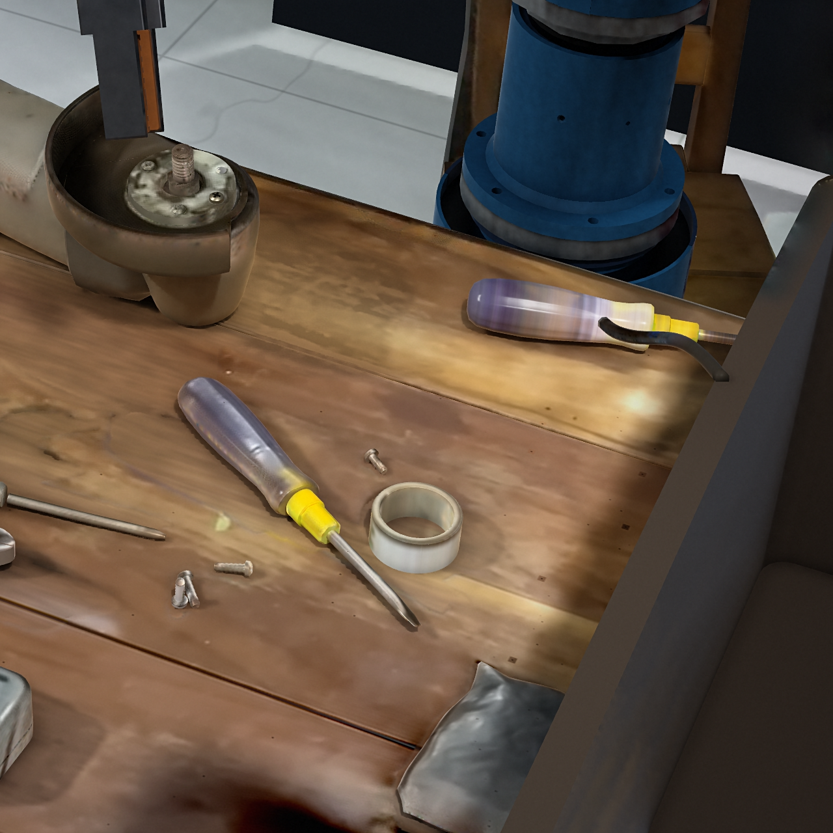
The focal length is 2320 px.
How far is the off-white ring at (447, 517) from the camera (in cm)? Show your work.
Physical size ≈ 3.9 cm
Opposite edges: (370, 522), (460, 533)
Size in pixels = √((460 − 370)² + (533 − 522)²) = 91 px
Depth = focal length × physical size ÷ size in pixels = 2320 × 3.9 ÷ 91 = 99.4 cm
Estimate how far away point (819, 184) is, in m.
0.906
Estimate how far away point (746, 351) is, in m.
0.820
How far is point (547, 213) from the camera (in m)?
1.363
